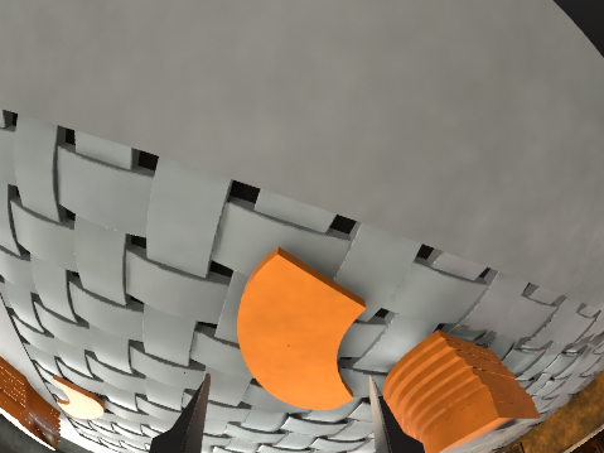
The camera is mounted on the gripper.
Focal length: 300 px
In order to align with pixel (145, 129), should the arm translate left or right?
left
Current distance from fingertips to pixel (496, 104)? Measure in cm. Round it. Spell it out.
twelve centimetres
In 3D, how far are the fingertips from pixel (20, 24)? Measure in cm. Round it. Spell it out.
seventeen centimetres
